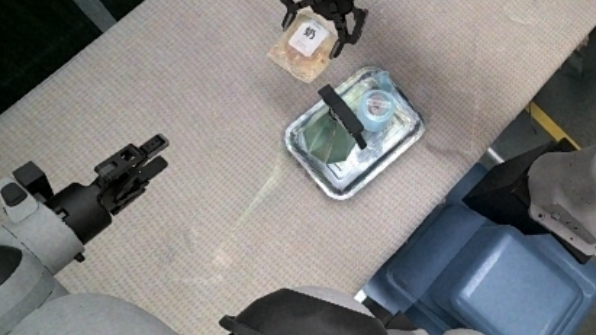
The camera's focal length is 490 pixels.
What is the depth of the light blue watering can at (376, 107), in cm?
97.2
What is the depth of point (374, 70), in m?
1.020
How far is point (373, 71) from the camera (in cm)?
102.0
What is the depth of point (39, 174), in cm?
62.3
